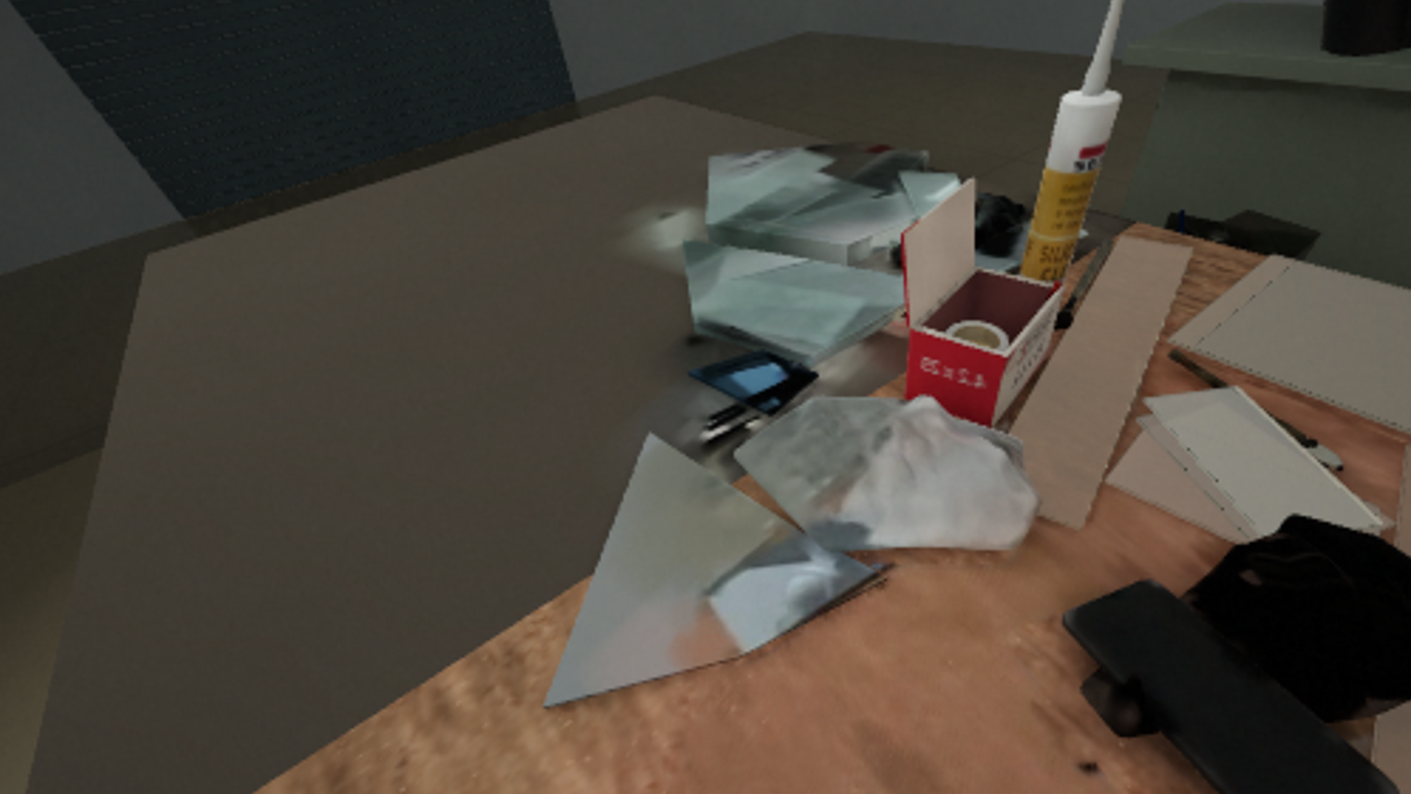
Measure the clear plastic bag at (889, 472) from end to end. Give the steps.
Physical size: about 22.5 cm
Endpoints: (751, 475), (1025, 471)
Size in pixels = sqrt((1025 - 751)^2 + (475 - 471)^2) = 274 px
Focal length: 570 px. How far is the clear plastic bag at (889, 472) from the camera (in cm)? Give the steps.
Distance from the camera = focal length * physical size / size in pixels = 570 * 22.5 / 274 = 46.8 cm
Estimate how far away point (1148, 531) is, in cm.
43.6
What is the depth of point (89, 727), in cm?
42.6
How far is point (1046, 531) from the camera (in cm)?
44.7
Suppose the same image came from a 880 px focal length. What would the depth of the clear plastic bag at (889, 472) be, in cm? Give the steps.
Distance from the camera = focal length * physical size / size in pixels = 880 * 22.5 / 274 = 72.3 cm
